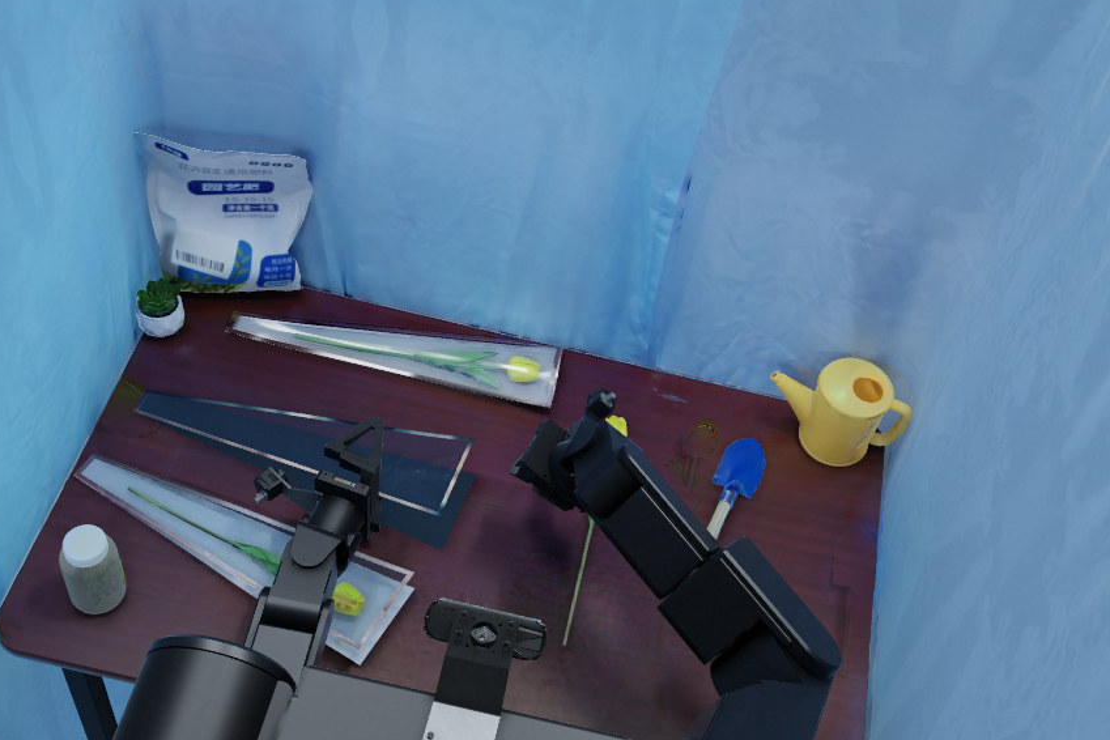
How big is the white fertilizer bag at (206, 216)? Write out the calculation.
Physical size ≈ 19.3 cm
Edges: (149, 210), (300, 227)
Apparent size = √((300 - 149)² + (227 - 210)²) = 152 px
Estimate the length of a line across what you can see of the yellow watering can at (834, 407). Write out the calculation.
Physical size ≈ 13.3 cm
Edges: (800, 424), (890, 381)
Apparent size = √((890 - 800)² + (424 - 381)²) = 100 px
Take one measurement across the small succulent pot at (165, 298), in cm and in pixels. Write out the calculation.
Physical size ≈ 7.7 cm
Edges: (160, 278), (160, 337)
Apparent size = 337 - 278 = 59 px
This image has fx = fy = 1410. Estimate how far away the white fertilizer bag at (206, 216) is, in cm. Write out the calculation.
Depth = focal length · physical size / apparent size = 1410 · 19.3 / 152 = 179.0 cm
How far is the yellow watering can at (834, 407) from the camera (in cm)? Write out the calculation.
Depth = focal length · physical size / apparent size = 1410 · 13.3 / 100 = 187.5 cm
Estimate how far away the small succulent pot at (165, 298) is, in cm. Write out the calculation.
Depth = focal length · physical size / apparent size = 1410 · 7.7 / 59 = 184.0 cm
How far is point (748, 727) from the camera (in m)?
1.223
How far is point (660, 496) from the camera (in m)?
1.465
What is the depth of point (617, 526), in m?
1.473
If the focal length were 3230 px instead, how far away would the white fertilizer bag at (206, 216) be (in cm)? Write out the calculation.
Depth = focal length · physical size / apparent size = 3230 · 19.3 / 152 = 410.1 cm
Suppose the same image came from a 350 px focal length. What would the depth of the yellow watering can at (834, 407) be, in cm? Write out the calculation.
Depth = focal length · physical size / apparent size = 350 · 13.3 / 100 = 46.5 cm
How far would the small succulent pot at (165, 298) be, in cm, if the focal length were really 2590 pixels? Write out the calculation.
Depth = focal length · physical size / apparent size = 2590 · 7.7 / 59 = 338.0 cm
